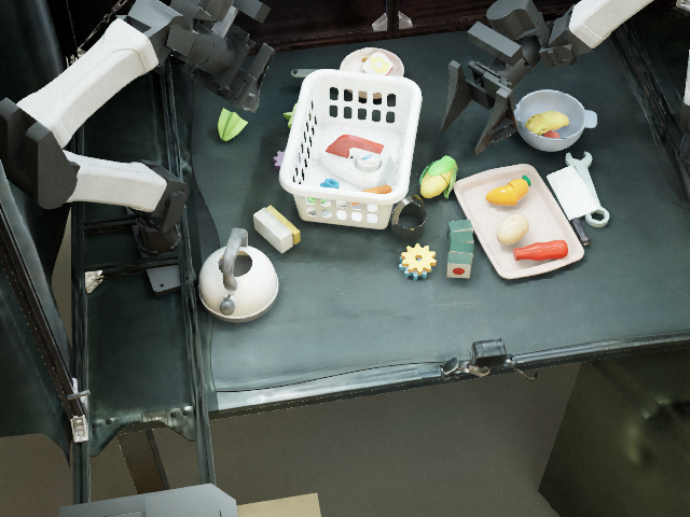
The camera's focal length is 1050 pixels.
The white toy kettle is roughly 12 cm across.
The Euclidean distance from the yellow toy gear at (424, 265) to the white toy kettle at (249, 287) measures 28 cm.
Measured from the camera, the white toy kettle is 156 cm away.
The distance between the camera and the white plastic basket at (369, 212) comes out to 166 cm.
